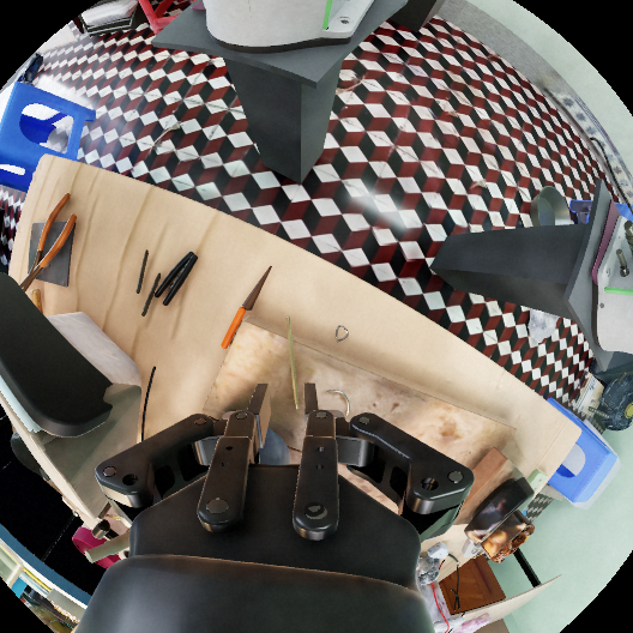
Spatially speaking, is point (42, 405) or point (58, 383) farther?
point (58, 383)

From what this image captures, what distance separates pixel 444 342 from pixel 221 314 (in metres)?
0.215

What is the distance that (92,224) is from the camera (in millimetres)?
203

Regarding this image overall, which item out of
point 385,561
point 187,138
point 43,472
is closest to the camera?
point 385,561

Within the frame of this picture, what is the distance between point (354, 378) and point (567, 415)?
138.3cm

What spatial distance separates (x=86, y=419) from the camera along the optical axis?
0.093m

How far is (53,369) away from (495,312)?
44.40 inches

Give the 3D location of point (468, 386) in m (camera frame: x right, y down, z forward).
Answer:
(0.169, 0.075, 0.260)

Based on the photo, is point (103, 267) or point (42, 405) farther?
point (103, 267)

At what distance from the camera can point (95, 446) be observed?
0.104 m

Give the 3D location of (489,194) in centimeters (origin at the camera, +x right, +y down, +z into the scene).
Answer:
(63.4, -45.3, 78.1)

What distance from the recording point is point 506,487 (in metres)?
0.220

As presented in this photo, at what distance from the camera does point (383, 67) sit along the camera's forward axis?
0.671 m

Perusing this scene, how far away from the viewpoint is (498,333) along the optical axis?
2.894 feet

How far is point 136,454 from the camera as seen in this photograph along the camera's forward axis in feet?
0.243

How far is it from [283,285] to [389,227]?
666mm

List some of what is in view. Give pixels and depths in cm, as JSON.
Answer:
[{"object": "copper stator", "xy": [506, 532], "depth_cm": 18.2}, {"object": "blue plastic stool", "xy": [74, 136], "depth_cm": 55.6}, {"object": "curved dark grey slab", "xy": [50, 393], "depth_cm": 8.5}]

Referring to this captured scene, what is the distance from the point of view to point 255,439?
115mm
